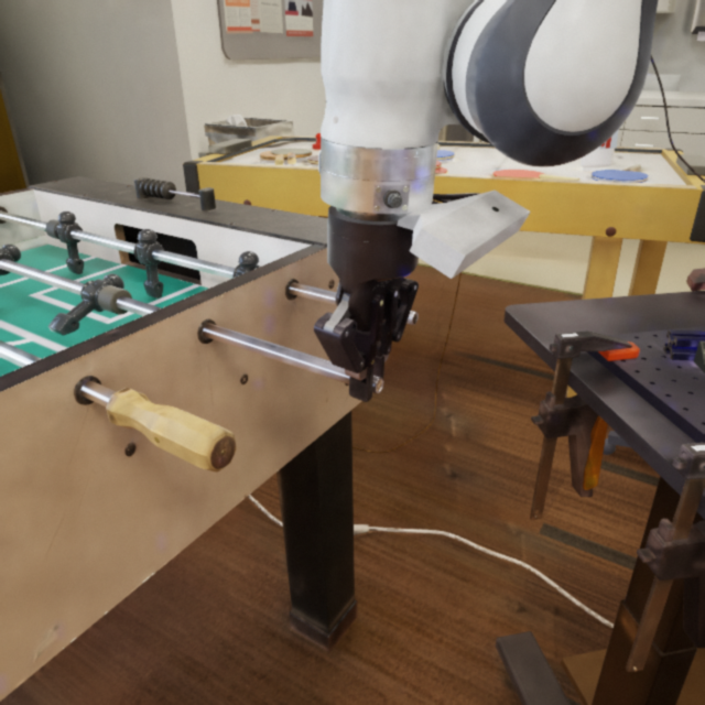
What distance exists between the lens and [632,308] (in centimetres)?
81.8

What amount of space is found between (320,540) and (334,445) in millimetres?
189

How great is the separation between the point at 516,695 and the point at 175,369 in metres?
0.948

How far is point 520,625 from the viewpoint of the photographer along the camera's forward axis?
4.139 feet

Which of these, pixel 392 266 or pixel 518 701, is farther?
pixel 518 701

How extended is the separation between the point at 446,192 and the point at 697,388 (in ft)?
4.119

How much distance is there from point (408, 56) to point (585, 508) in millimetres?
1463

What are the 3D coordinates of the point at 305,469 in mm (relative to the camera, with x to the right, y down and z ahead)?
(-80, 200, 1008)

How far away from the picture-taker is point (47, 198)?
3.733ft

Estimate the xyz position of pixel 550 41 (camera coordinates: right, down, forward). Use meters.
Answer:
(0.104, -0.163, 0.310)

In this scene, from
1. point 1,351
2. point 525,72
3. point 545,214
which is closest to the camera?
point 525,72

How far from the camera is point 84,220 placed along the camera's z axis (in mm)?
1099

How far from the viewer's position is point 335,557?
1.128 m

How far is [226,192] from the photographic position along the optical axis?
196.7cm

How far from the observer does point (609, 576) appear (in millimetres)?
1374

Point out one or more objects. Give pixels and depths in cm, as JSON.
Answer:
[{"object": "rod", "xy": [204, 445], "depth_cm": 44.6}]

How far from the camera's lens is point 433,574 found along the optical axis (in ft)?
4.543

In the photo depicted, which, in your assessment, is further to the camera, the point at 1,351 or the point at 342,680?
the point at 342,680
